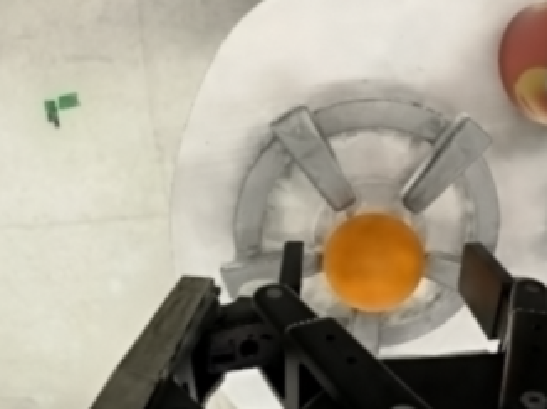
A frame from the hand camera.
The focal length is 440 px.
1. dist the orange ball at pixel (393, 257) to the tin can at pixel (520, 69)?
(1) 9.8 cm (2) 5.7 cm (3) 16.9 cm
1
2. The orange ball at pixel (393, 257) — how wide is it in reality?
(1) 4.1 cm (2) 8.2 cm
1
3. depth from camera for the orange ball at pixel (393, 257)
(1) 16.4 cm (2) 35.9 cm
1
